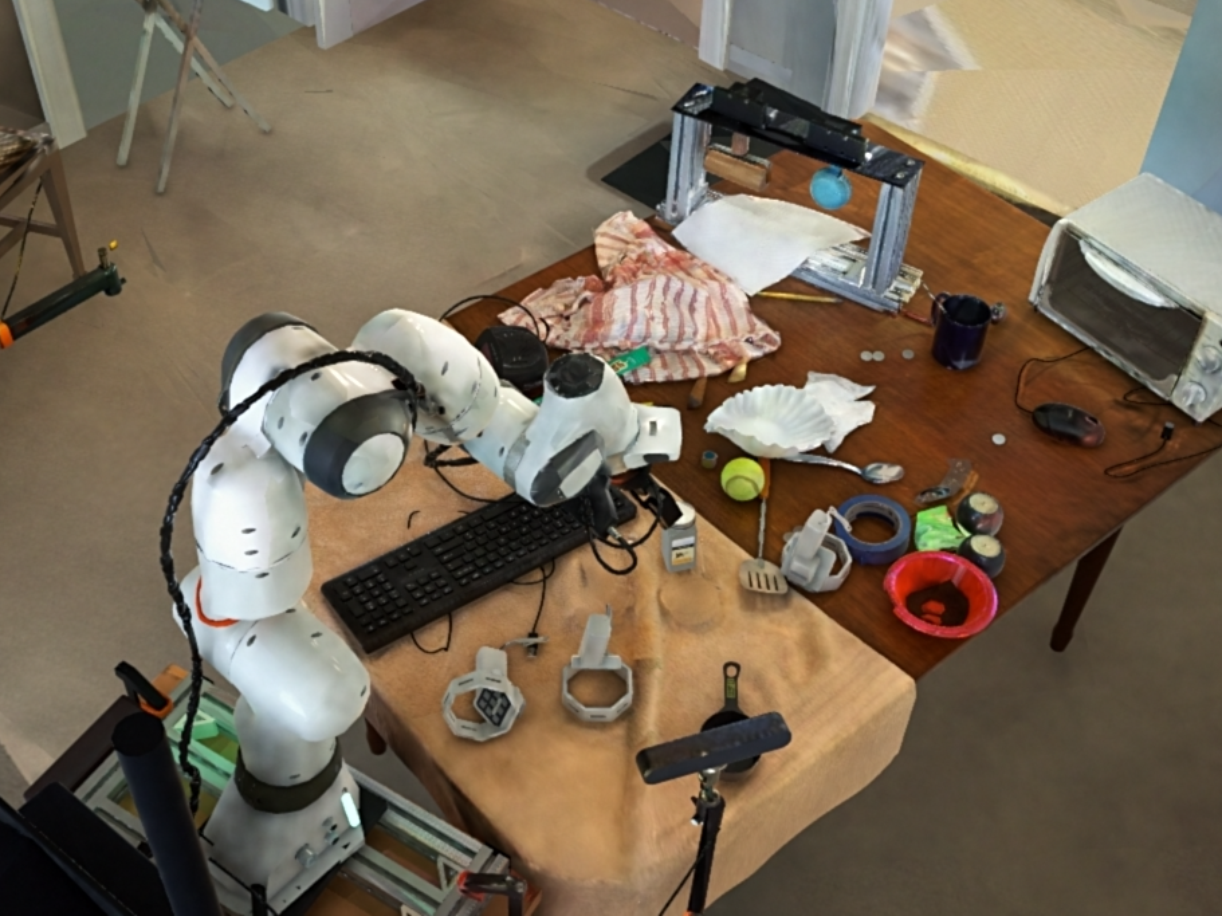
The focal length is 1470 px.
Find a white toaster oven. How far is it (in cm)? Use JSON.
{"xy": [1147, 318], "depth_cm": 229.1}
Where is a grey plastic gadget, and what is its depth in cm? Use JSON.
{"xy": [597, 645], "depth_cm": 188.2}
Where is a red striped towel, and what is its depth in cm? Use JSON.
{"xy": [655, 305], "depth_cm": 242.2}
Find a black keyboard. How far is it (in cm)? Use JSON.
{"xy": [397, 594], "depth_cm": 204.2}
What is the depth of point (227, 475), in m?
1.360
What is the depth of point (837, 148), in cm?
237.7
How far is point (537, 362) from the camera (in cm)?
235.2
